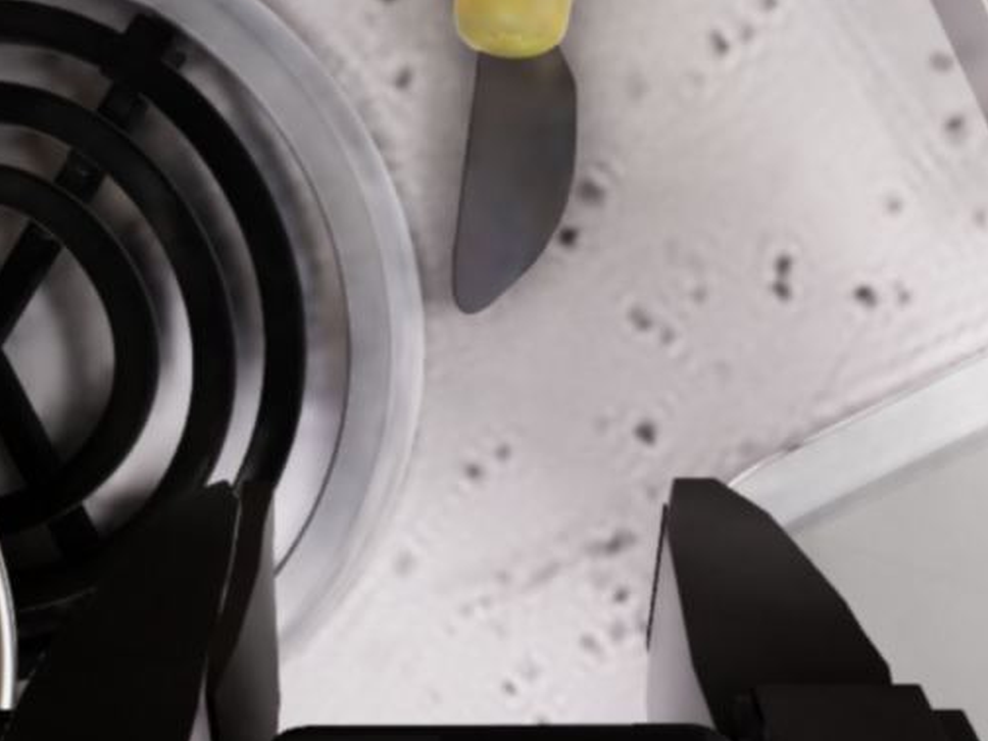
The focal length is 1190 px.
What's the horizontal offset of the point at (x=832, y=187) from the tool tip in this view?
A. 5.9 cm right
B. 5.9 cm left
A
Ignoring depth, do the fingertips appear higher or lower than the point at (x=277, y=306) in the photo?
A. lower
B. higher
A
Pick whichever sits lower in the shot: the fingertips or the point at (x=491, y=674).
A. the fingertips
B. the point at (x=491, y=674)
B
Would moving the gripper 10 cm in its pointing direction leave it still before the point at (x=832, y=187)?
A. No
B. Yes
A
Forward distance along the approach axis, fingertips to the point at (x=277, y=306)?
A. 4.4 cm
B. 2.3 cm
A
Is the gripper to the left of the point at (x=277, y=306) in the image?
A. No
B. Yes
A
